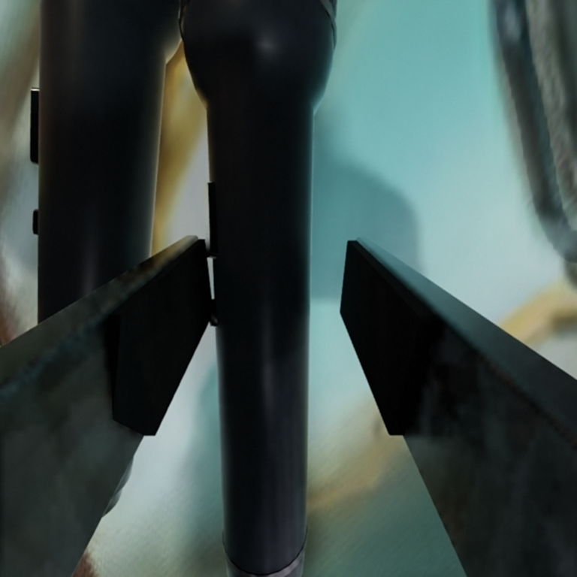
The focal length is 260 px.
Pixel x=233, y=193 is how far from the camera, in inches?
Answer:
Approx. 3.0 in
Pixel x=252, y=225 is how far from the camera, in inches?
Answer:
Approx. 3.0 in
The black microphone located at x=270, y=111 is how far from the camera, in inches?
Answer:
Approx. 2.9 in
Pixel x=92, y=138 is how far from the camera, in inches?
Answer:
Approx. 3.1 in
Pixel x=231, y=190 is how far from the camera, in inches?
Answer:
Approx. 3.0 in
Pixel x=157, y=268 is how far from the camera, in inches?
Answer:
Approx. 2.3 in
